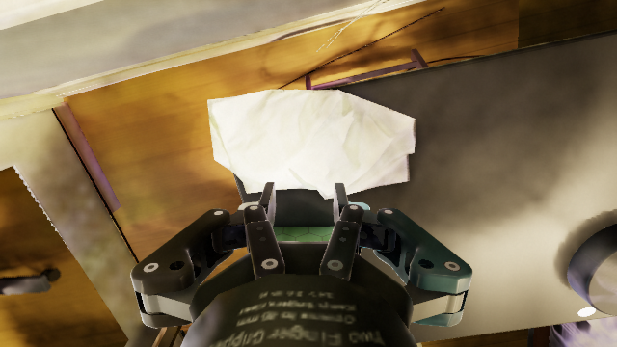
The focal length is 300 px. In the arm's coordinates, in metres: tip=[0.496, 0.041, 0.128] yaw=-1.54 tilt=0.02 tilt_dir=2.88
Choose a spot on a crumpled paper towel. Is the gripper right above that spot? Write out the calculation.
Crumpled paper towel: at (295, 140)
Going straight down, the gripper lands at: (306, 154)
Offset right in the picture ≈ -0.011 m
Offset up in the picture ≈ 0.015 m
Picture right, in the arm's axes = (cos(yaw), sin(yaw)) = (cos(-1.54), sin(-1.54)) = (0.031, -1.000)
Picture up, in the arm's axes = (-sin(yaw), cos(yaw)) = (1.000, 0.031)
Move = offset right × picture right + offset up × picture up = -0.011 × (0.031, -1.000) + 0.015 × (1.000, 0.031) = (0.015, 0.011) m
Target = tip + move = (0.496, 0.041) + (0.015, 0.011) = (0.511, 0.052) m
Distance to move = √(0.015² + 0.011²) = 0.019 m
Lined up (within 0.02 m)? 0.019 < 0.02, so yes
